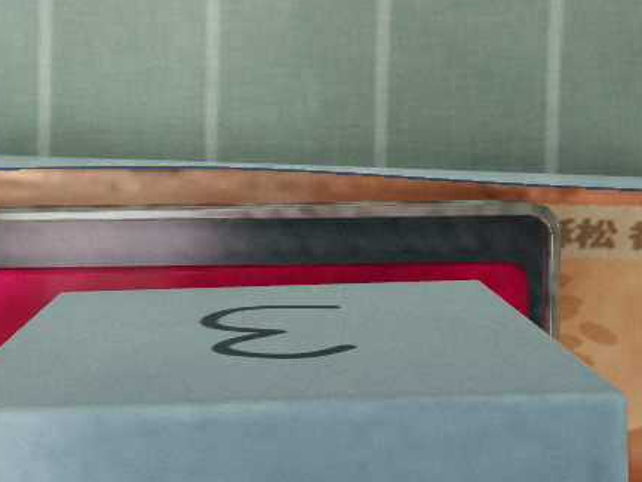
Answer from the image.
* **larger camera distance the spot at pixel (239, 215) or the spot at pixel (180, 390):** spot at pixel (239, 215)
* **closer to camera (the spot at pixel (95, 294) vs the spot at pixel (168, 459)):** spot at pixel (168, 459)
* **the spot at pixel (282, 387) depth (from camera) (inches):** 4.4
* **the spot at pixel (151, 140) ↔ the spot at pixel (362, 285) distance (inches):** 3.4
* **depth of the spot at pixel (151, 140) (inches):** 9.4
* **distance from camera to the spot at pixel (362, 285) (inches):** 6.8
